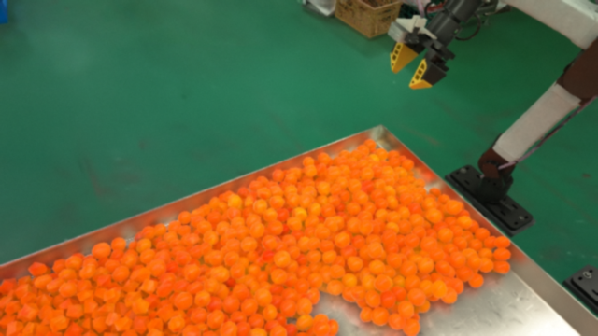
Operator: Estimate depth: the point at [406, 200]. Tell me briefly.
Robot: I'd estimate 0.944 m.
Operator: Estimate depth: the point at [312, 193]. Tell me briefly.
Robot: I'd estimate 0.935 m.
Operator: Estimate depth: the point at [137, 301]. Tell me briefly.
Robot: I'd estimate 0.727 m.
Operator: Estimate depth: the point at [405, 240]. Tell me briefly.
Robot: I'd estimate 0.866 m.
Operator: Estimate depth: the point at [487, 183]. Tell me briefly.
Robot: I'd estimate 0.978 m.
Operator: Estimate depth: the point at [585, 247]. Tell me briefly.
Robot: I'd estimate 1.981 m.
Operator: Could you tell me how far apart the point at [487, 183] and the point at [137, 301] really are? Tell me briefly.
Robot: They're about 0.766 m apart.
